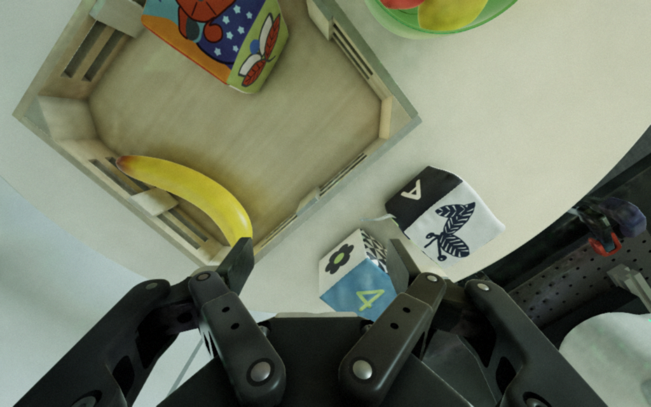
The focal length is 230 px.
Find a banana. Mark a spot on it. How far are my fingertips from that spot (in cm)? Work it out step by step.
Where the fingertips would meet: at (320, 240), depth ≈ 15.9 cm
Banana: at (194, 193), depth ≈ 26.6 cm
Forward = object depth - fingertip depth = 26.6 - 15.9 = 10.7 cm
Right of the fingertips ≈ -14.8 cm
Down from the fingertips ≈ -3.7 cm
Distance = √(forward² + right² + down²) = √(10.7² + (-14.8)² + (-3.7)²) = 18.6 cm
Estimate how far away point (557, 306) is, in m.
0.43
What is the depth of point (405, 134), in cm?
23.1
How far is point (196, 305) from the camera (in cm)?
8.8
